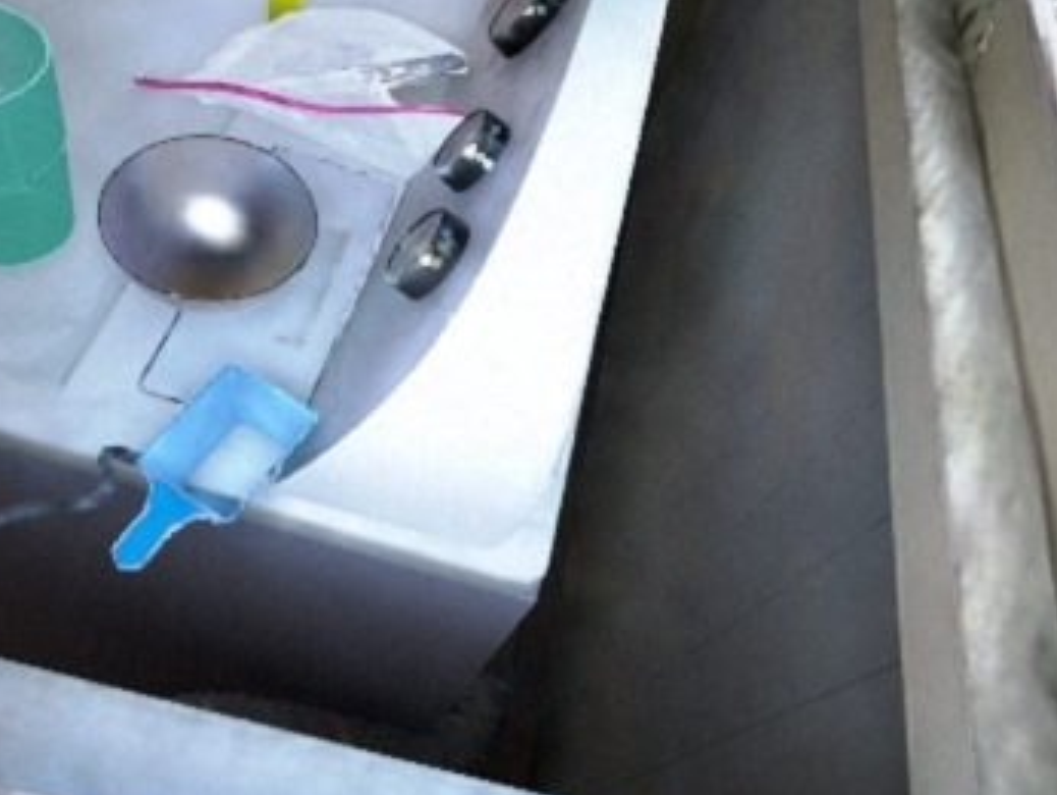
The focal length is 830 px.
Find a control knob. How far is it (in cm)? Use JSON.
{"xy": [426, 273], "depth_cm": 44.5}
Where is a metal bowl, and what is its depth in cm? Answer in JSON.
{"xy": [200, 215], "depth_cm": 55.4}
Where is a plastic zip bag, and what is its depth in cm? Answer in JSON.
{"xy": [297, 77], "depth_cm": 60.9}
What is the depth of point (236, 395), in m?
0.485
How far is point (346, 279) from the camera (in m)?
0.574
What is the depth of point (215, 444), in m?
0.484
